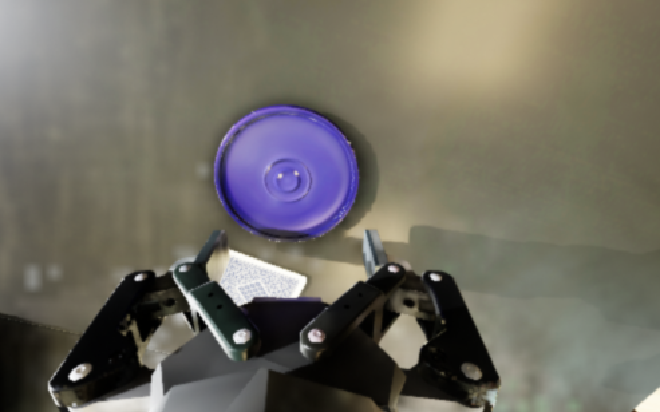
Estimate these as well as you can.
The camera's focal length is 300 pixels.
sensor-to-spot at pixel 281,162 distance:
180 millimetres
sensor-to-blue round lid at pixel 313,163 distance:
181 millimetres
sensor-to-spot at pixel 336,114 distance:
175 millimetres
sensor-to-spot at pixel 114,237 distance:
202 millimetres
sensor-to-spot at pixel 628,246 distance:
227 millimetres
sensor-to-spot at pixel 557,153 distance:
193 millimetres
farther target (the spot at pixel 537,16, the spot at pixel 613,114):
The spot at pixel 613,114
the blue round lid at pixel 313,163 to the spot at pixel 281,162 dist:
19 millimetres
